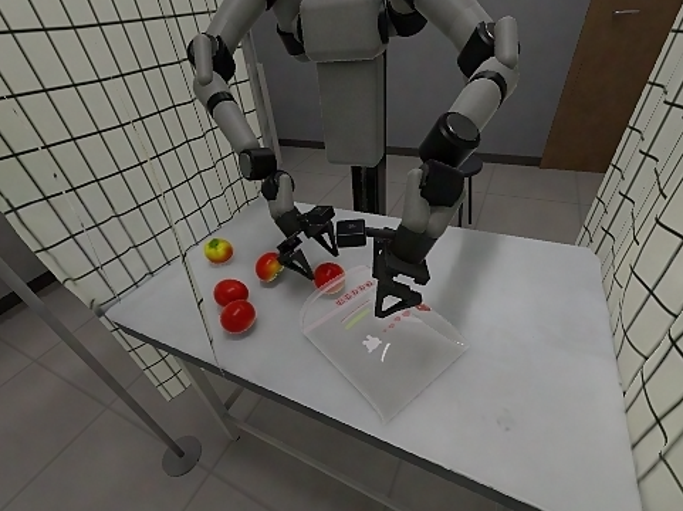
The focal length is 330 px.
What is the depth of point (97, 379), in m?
1.524
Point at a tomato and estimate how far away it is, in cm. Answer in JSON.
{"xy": [243, 318], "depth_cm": 64.5}
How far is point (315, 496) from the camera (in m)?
1.081
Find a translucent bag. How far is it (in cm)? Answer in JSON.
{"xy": [384, 366], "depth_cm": 50.6}
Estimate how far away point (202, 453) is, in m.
1.221
